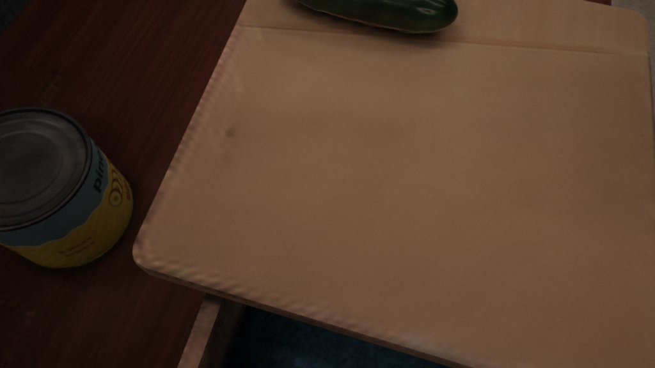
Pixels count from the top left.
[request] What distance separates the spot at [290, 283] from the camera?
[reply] 0.130 m
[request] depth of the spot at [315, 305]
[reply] 0.127 m
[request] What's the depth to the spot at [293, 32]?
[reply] 0.171 m
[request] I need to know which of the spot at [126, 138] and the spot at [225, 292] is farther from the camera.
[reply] the spot at [126, 138]
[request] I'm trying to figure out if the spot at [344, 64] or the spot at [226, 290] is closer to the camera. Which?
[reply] the spot at [226, 290]
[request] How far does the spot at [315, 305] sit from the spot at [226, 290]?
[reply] 0.026 m
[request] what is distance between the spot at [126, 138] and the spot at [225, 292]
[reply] 0.178 m
